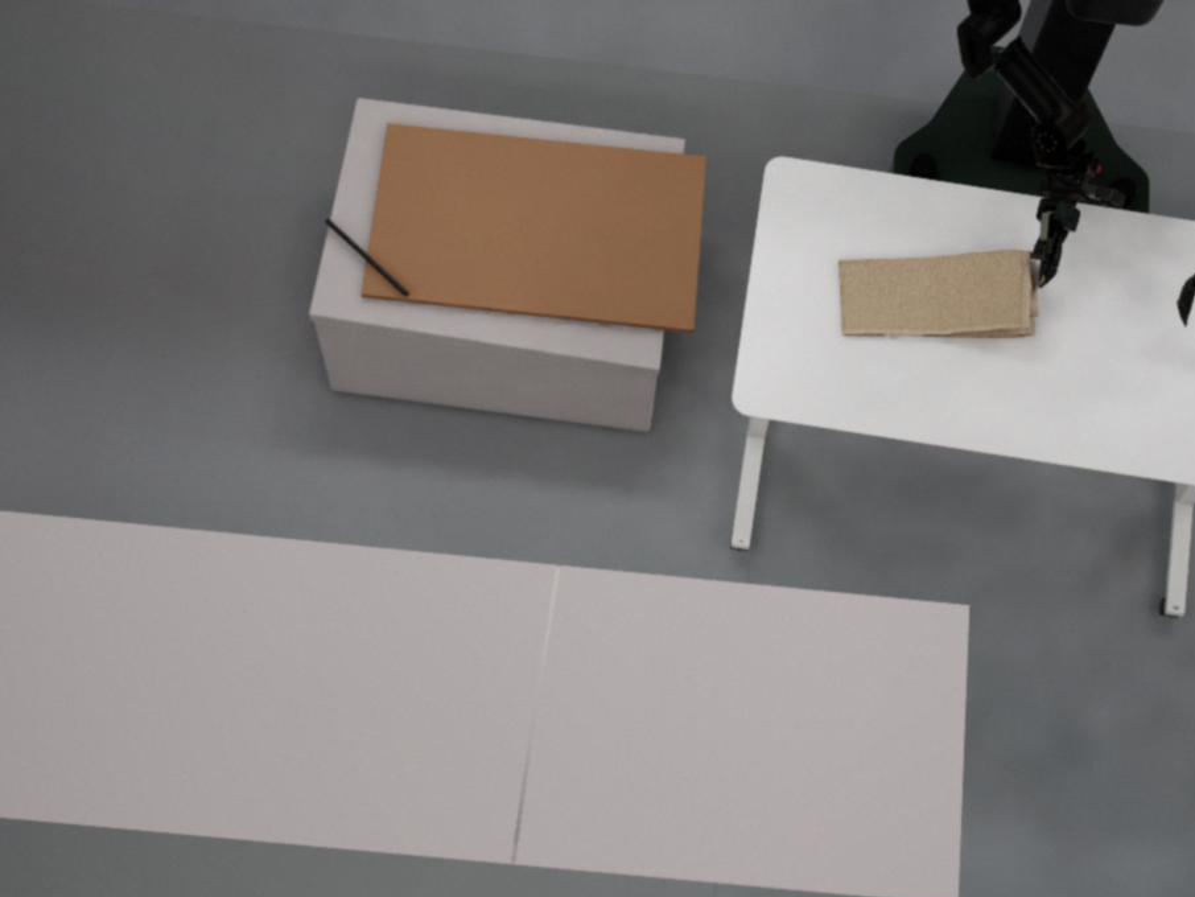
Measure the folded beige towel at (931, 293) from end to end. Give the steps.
True span ≈ 39.7 cm
Opposite edges: (839, 293), (1037, 293)
Apparent span = 1037 − 839 = 198 px
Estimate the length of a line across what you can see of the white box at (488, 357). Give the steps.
True span ≈ 81.0 cm
Opposite edges: (311, 302), (652, 408)
Apparent span = √((652 − 311)² + (408 − 302)²) = 357 px
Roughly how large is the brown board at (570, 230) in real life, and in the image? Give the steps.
True span ≈ 73.3 cm
Opposite edges: (373, 210), (699, 244)
Apparent span = √((699 − 373)² + (244 − 210)²) = 328 px
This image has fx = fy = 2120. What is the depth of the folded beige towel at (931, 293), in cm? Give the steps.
Distance from the camera = focal length × true span ÷ apparent span = 2120 × 39.7 ÷ 198 = 425.1 cm
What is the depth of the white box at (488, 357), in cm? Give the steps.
Distance from the camera = focal length × true span ÷ apparent span = 2120 × 81.0 ÷ 357 = 481.0 cm
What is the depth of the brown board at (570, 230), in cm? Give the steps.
Distance from the camera = focal length × true span ÷ apparent span = 2120 × 73.3 ÷ 328 = 473.8 cm
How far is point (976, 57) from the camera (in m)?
4.198
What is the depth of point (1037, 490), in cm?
506.0
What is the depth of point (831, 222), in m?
4.390
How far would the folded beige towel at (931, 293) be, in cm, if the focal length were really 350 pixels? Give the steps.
Distance from the camera = focal length × true span ÷ apparent span = 350 × 39.7 ÷ 198 = 70.2 cm
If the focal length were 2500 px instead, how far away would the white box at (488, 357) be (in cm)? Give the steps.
Distance from the camera = focal length × true span ÷ apparent span = 2500 × 81.0 ÷ 357 = 567.2 cm
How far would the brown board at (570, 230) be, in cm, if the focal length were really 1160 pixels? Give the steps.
Distance from the camera = focal length × true span ÷ apparent span = 1160 × 73.3 ÷ 328 = 259.2 cm
